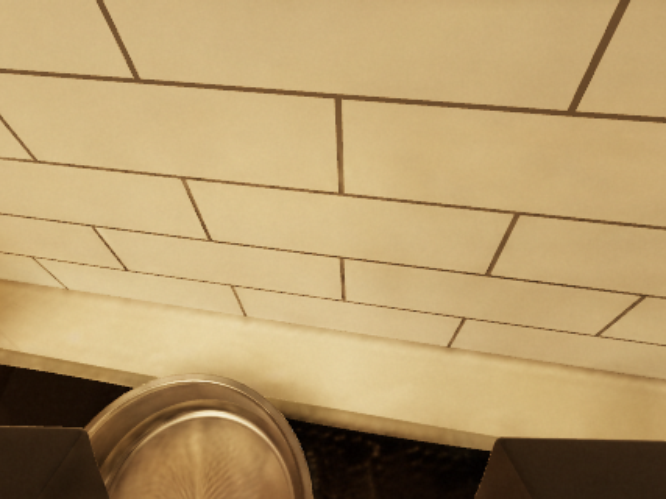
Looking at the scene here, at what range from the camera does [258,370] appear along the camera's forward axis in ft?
0.762

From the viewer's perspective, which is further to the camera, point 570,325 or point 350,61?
point 570,325

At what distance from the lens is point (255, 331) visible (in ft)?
0.794

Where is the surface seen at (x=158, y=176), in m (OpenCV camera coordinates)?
(-0.055, -0.023, 0.152)

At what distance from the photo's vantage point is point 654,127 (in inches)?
4.22

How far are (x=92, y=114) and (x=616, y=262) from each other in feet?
0.515

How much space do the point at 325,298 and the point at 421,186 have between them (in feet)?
0.290

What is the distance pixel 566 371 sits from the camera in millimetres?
228

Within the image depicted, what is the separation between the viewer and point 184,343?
24.0 cm

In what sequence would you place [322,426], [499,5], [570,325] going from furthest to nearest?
[322,426]
[570,325]
[499,5]

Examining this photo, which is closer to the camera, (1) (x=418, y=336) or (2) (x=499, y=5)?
(2) (x=499, y=5)

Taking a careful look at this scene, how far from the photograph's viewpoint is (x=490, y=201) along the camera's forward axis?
0.137m

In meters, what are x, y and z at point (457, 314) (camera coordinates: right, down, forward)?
(0.050, 0.026, 0.203)

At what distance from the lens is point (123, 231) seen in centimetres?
18.8

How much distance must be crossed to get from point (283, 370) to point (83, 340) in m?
0.103

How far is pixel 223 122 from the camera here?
0.126m

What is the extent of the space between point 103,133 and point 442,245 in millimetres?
107

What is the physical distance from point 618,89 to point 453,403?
15.8cm

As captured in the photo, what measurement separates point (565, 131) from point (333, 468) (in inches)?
6.26

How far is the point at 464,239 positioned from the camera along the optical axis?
0.155 metres

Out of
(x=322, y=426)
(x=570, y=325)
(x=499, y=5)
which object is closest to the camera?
(x=499, y=5)

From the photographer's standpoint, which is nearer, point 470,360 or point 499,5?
point 499,5

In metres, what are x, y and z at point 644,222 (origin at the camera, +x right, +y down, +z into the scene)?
(0.082, -0.007, 0.135)
